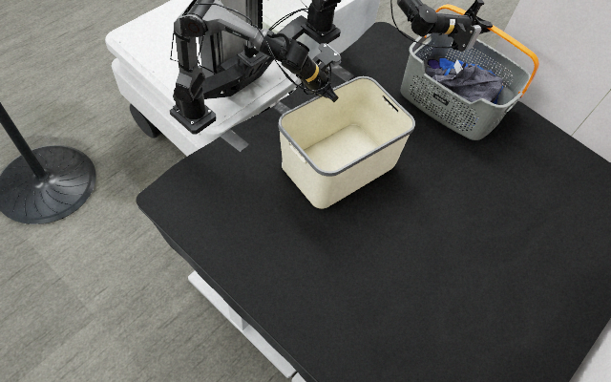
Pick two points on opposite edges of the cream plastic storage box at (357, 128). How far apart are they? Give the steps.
Actual span ≈ 39.2 cm
Edge pixels: (285, 172), (399, 104)
Apparent span = √((399 − 285)² + (172 − 104)²) = 133 px
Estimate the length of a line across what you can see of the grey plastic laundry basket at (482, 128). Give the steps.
Actual span ≈ 34.0 cm
Edge pixels: (434, 119), (496, 26)
Apparent span = √((496 − 434)² + (119 − 26)²) = 112 px
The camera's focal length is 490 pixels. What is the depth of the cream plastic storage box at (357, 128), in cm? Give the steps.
Distance from the camera = focal length × actual span / apparent span = 490 × 39.2 / 133 = 144.4 cm
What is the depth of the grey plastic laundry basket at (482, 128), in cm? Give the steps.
Distance from the camera = focal length × actual span / apparent span = 490 × 34.0 / 112 = 148.8 cm
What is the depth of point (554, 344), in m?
1.273
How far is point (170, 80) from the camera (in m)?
1.876
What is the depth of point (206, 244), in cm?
134.6
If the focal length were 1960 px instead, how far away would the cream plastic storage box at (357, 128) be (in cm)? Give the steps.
Distance from the camera = focal length × actual span / apparent span = 1960 × 39.2 / 133 = 577.7 cm
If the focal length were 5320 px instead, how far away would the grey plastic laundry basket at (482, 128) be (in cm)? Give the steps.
Distance from the camera = focal length × actual span / apparent span = 5320 × 34.0 / 112 = 1615.0 cm
